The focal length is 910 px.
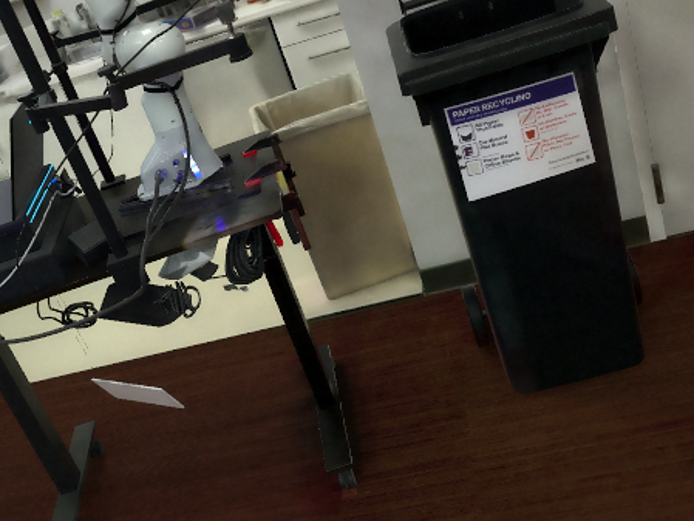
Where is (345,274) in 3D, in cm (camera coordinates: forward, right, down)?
(323.6, -0.6, 4.9)

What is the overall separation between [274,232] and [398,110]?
78.3 cm

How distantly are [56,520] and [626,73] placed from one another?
81.67 inches

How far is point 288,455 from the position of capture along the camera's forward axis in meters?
2.597

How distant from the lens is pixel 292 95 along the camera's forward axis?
3.280 meters

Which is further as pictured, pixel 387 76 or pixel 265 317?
pixel 265 317

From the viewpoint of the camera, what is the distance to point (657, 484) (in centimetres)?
210.2

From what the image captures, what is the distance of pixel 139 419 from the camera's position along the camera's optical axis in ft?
9.819

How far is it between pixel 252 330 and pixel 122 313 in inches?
45.80

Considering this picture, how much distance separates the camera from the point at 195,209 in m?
2.158

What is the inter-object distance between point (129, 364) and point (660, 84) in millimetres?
2046

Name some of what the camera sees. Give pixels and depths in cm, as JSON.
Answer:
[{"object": "clamp", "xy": [291, 203], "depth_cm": 221.3}, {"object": "big black bin", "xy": [557, 234], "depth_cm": 226.0}]

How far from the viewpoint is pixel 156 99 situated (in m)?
2.130

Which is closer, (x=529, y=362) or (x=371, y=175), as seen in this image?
(x=529, y=362)

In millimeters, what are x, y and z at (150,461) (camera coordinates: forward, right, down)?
(2773, -599, 613)

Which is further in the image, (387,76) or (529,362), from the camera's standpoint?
(387,76)

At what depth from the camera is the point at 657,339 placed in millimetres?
2548

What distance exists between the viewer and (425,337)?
9.513ft
